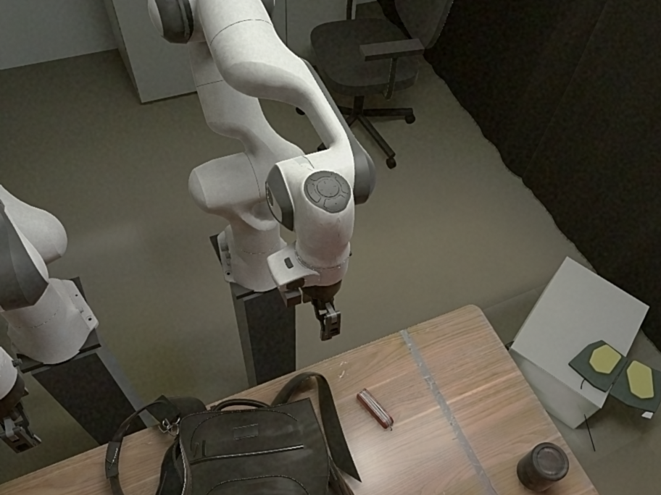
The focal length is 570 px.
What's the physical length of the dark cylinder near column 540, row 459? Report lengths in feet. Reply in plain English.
Lengthwise, the dark cylinder near column 540, row 459 comes in at around 0.4 ft.
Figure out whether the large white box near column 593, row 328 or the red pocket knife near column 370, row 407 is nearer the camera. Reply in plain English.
In the depth comparison of the red pocket knife near column 370, row 407 and the large white box near column 593, row 328, the closer one is the red pocket knife.
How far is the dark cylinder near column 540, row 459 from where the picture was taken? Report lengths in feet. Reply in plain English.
The camera's distance to the dark cylinder near column 540, row 459 comes out to 3.9 ft.
